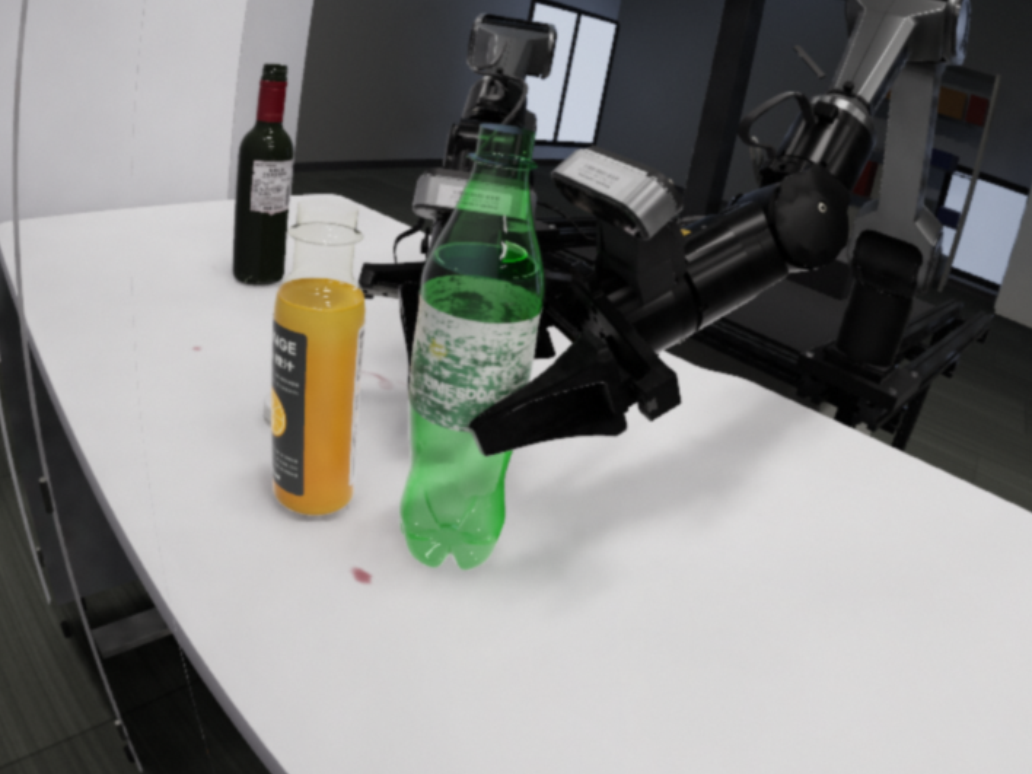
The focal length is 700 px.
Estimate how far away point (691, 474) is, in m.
0.530
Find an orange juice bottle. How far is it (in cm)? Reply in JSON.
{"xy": [331, 312], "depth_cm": 34.9}
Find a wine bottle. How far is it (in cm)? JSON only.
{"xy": [252, 207], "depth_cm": 68.0}
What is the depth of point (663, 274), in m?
0.362
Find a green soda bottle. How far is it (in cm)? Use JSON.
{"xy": [475, 276], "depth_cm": 30.8}
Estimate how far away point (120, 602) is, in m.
1.067
